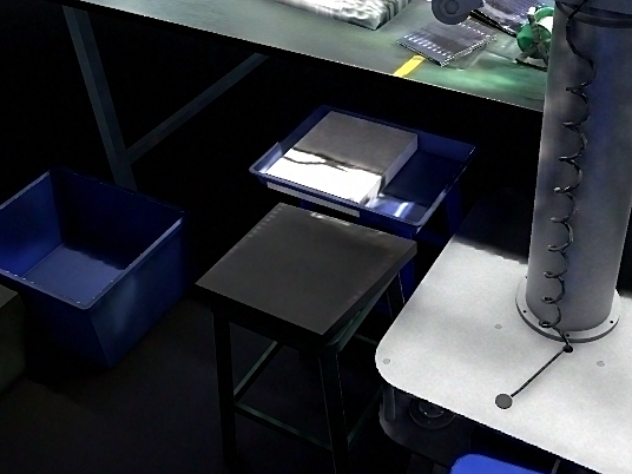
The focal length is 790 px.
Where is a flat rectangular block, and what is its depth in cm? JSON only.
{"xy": [370, 152], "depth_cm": 170.2}
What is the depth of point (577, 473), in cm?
136.1
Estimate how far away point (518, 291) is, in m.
1.475
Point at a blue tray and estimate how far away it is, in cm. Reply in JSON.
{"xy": [433, 170], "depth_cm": 170.9}
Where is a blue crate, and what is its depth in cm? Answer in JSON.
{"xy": [45, 239], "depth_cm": 221.2}
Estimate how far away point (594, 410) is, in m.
1.274
